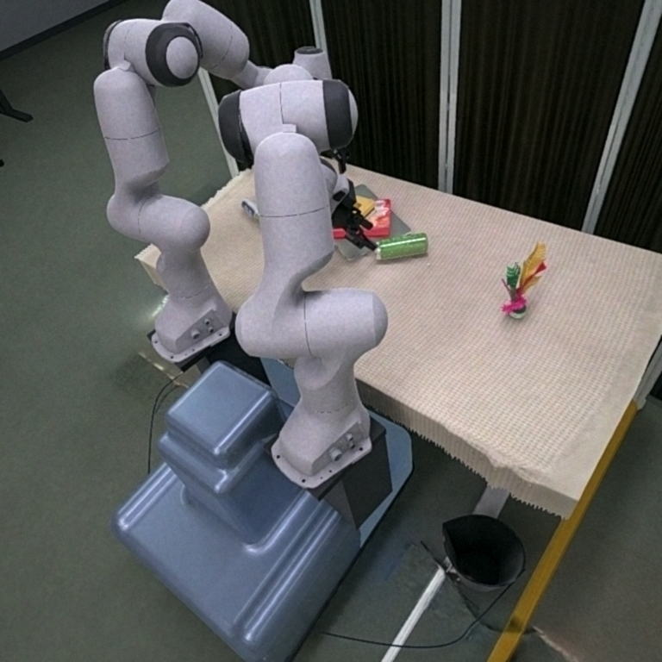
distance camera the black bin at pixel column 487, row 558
Depth: 1.59 m.
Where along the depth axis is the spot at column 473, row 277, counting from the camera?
I'd estimate 1.37 m.
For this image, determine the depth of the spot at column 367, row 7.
About 1.82 m from the camera.
